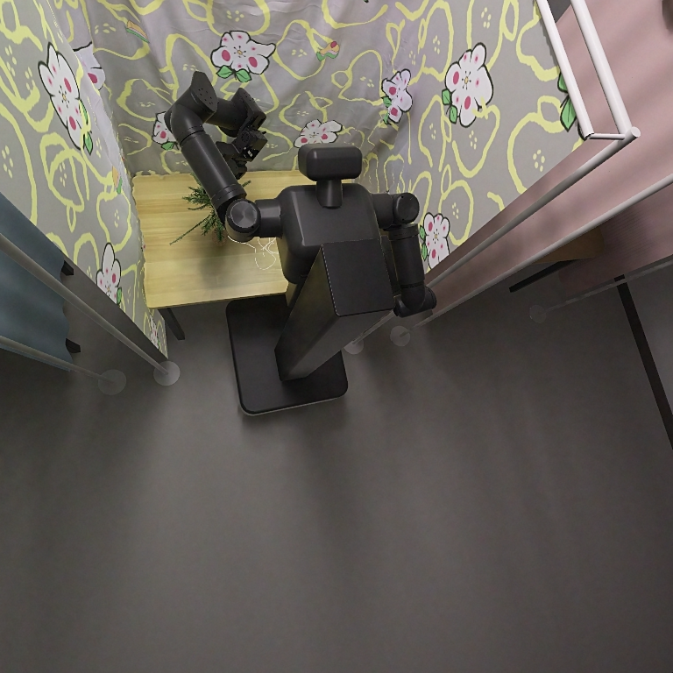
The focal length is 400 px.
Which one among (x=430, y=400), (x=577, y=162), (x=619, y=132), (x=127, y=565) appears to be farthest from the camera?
(x=430, y=400)

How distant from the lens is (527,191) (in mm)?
1504

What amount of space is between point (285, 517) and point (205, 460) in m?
0.55

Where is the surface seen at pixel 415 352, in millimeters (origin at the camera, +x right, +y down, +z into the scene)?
(527, 108, 2645)

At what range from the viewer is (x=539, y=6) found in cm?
79.8

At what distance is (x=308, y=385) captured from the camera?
2103 millimetres

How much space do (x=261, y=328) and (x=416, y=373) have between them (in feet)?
3.58

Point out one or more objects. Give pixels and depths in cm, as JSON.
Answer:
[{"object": "small green artificial tree", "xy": [216, 235], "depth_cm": 157.5}]

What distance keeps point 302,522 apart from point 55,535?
48.49 inches

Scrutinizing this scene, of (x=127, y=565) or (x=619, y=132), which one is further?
(x=127, y=565)

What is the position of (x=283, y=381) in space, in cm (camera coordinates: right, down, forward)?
(-27.6, 23.5, 207.6)

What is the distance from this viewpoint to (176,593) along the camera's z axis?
2.03 metres

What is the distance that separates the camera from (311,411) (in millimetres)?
2398

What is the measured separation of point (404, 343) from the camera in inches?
103.60

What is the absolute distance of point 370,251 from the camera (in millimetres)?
944

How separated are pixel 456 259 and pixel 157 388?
1763mm

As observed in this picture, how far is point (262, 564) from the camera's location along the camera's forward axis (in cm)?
215.3

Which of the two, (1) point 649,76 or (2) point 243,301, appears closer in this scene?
(1) point 649,76
